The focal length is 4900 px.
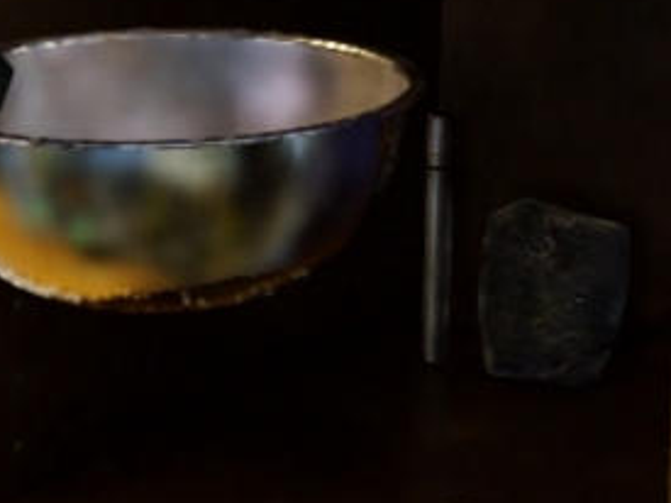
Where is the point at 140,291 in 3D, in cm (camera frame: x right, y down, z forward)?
(-6.9, 1.4, 172.8)

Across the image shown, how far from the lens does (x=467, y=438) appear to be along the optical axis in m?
2.209

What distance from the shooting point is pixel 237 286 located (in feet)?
5.693

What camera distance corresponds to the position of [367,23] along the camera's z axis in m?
2.297

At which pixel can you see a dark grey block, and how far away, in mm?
[538,328], 2289 mm

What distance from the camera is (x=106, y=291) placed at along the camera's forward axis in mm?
1731

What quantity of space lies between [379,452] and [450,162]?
0.575 ft

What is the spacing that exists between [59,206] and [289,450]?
498mm

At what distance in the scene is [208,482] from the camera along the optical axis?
2140 millimetres

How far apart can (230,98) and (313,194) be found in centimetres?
15.4

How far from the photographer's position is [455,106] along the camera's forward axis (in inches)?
92.95

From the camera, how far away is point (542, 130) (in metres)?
2.337

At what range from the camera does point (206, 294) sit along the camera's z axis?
5.689ft

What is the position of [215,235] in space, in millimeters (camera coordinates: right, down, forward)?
(-42, -6, 1709)

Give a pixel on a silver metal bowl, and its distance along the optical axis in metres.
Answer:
(79,128), 1.862 metres

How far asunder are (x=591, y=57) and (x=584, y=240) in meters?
0.090

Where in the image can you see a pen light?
(442, 218)
